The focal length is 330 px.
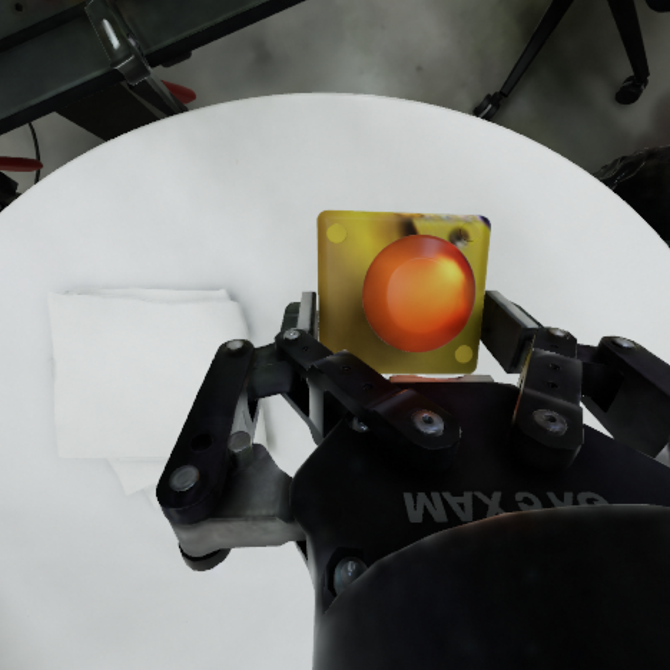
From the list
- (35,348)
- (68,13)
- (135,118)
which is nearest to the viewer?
(68,13)

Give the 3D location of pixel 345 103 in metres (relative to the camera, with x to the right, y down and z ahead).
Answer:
(0.009, -0.192, 0.265)

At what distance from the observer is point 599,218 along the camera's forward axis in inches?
11.76

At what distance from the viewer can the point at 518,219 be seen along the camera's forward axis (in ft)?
0.965

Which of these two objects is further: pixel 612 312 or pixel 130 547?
pixel 130 547

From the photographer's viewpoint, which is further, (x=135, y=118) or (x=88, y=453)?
(x=135, y=118)

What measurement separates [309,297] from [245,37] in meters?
1.112

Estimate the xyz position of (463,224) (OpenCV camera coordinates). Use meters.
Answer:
(0.053, -0.046, 0.136)

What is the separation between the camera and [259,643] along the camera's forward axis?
37.5 cm

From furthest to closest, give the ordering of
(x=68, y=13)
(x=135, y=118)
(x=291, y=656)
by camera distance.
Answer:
(x=135, y=118)
(x=291, y=656)
(x=68, y=13)

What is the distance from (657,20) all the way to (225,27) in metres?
1.387

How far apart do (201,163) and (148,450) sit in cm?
25.0

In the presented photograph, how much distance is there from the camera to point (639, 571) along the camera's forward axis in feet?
0.106

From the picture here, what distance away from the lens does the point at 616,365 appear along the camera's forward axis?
106 mm

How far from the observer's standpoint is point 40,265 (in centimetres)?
27.6

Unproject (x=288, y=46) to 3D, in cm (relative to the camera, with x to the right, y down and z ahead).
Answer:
(-13.1, -80.7, 88.2)

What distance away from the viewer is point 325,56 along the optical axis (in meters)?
0.893

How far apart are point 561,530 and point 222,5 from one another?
0.349 meters

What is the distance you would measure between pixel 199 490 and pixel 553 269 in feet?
1.128

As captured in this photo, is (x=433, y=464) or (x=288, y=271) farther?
(x=288, y=271)

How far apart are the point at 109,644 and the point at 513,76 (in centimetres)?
133.9

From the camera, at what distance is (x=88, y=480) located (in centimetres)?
32.1

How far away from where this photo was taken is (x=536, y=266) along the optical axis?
30.4 centimetres
